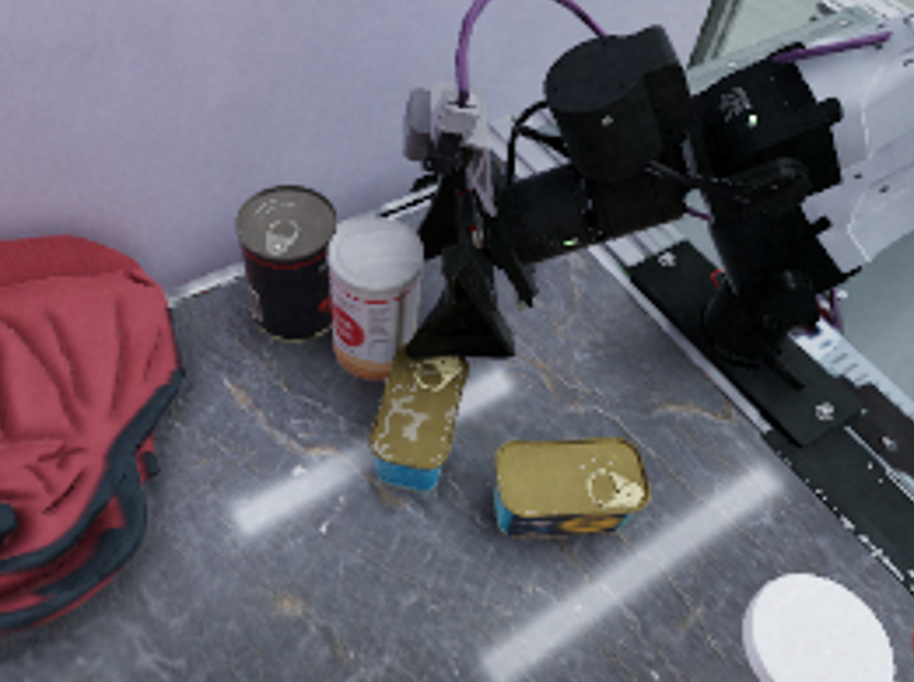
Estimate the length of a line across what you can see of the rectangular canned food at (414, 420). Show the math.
Physical size: about 9.4 cm
Endpoints: (399, 485), (429, 357)
Apparent size = sqrt((429 - 399)^2 + (485 - 357)^2) = 131 px
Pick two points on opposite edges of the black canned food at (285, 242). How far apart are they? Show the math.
Physical size: about 12.4 cm
Endpoints: (285, 185), (285, 342)
Apparent size = 342 - 185 = 157 px
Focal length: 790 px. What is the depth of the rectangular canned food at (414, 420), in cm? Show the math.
Depth = focal length * physical size / apparent size = 790 * 9.4 / 131 = 56.7 cm
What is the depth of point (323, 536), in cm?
54.3
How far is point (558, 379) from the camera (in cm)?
62.9
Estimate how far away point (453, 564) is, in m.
0.535
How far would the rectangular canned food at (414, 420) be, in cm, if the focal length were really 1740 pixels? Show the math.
Depth = focal length * physical size / apparent size = 1740 * 9.4 / 131 = 124.9 cm
